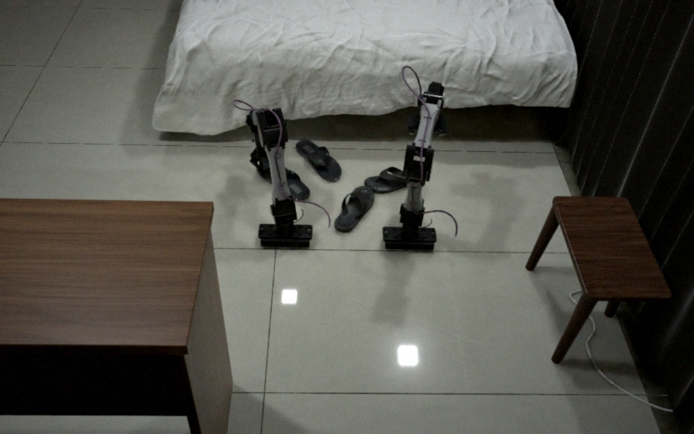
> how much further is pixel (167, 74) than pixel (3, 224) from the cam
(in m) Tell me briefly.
The gap is 1.24 meters.
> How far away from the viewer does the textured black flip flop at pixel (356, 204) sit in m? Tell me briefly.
Looks like 2.69 meters.
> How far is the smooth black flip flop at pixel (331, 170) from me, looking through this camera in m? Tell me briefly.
2.83 meters or so.
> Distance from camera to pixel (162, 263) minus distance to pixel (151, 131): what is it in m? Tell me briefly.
That's about -1.54 meters.
